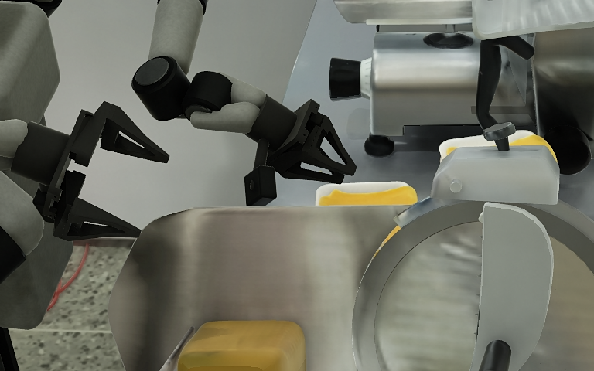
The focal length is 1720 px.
Estimate the distance from the camera to the red twine at <58, 293>. Reply in plain English.
Measured from the camera, the red twine at <58, 293> is 3.61 m away.

Check which of the surface at <541, 199> and the surface at <377, 123> is farther from the camera. Reply in plain English.
Between the surface at <377, 123> and the surface at <541, 199>, the one that lies farther from the camera is the surface at <377, 123>.

depth from camera for the silver deli slicer at <501, 338>
Reply in plain English.
In this image, the depth of the silver deli slicer at <501, 338> is roughly 1.69 m.

